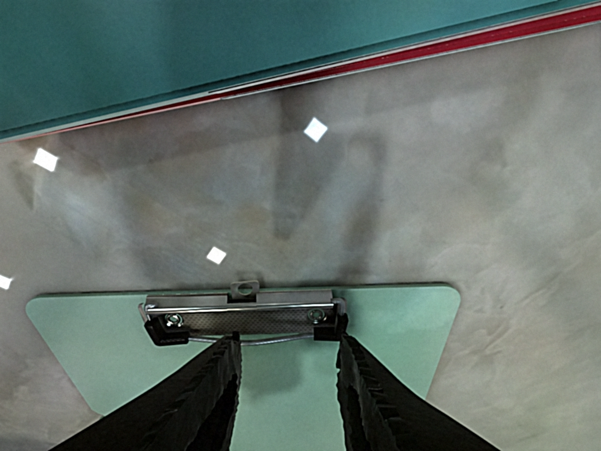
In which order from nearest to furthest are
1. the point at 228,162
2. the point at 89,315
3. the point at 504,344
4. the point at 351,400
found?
the point at 351,400
the point at 228,162
the point at 89,315
the point at 504,344

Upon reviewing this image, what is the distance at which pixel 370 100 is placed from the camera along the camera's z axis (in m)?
0.092

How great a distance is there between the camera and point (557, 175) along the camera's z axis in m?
0.107

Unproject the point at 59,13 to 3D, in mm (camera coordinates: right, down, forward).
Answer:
(-46, -41, 49)

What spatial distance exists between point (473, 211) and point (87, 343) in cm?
20.5

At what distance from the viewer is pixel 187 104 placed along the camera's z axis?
0.075 meters

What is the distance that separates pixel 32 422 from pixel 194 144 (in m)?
0.235

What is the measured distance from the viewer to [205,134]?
0.095 meters

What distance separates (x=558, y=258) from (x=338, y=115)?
13.0 cm

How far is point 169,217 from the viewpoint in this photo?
4.35 inches

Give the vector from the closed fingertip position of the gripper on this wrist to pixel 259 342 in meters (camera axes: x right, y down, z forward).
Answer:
(-0.016, 0.014, 0.041)

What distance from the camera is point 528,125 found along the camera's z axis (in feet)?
0.319

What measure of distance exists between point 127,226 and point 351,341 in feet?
0.338

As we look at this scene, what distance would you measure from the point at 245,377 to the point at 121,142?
14.2 cm

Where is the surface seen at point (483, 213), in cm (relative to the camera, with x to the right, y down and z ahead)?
(8.1, -0.5, 11.4)

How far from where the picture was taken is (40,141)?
0.311ft

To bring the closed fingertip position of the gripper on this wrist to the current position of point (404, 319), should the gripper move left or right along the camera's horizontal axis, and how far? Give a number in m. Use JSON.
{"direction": "right", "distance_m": 0.060}

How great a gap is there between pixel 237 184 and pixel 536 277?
6.10 inches

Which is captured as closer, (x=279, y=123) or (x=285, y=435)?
(x=279, y=123)

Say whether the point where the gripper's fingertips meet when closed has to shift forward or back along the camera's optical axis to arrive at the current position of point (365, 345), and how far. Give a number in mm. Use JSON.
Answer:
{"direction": "forward", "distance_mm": 58}

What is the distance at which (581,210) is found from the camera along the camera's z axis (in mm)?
115

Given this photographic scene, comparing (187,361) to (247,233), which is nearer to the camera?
(247,233)

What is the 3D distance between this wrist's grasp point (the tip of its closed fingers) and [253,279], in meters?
0.047

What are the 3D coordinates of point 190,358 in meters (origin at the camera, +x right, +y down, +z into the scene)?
(-0.063, 0.076, 0.147)

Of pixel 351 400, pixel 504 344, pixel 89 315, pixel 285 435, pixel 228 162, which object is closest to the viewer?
pixel 351 400

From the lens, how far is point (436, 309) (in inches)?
5.31
